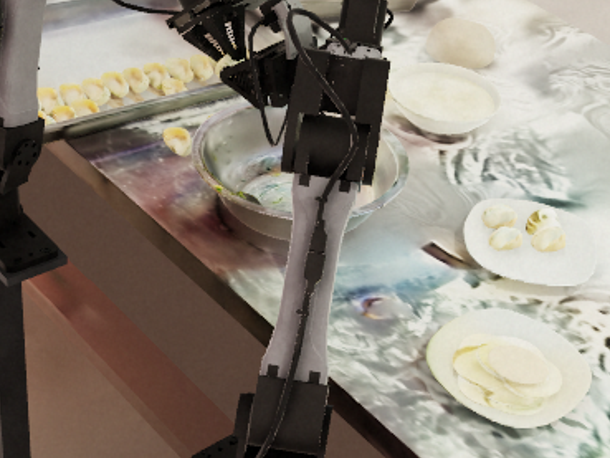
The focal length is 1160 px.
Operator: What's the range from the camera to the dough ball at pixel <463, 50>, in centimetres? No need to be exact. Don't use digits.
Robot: one hundred ninety-seven centimetres
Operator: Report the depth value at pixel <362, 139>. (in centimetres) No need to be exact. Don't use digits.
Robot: one hundred twelve centimetres
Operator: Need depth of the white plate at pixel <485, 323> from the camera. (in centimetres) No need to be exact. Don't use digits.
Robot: one hundred forty-four centimetres
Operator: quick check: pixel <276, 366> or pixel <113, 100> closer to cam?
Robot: pixel <276, 366>
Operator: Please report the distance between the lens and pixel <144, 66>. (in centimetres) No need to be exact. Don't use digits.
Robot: one hundred eighty-three centimetres
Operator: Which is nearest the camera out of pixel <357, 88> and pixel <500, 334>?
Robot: pixel <357, 88>
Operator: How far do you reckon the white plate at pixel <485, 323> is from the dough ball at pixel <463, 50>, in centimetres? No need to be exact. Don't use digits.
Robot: sixty-eight centimetres
